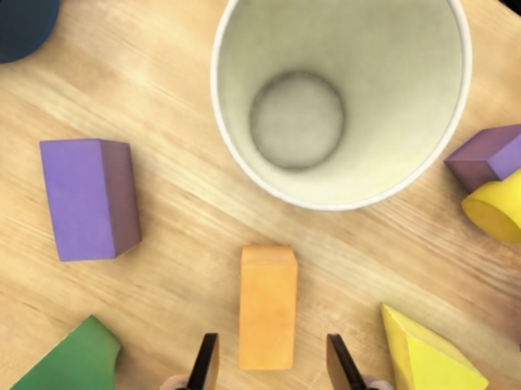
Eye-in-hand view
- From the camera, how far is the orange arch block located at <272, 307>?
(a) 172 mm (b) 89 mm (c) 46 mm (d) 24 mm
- a
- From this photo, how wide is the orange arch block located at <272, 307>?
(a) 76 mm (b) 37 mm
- b
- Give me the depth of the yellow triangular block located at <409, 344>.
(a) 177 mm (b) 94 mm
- a
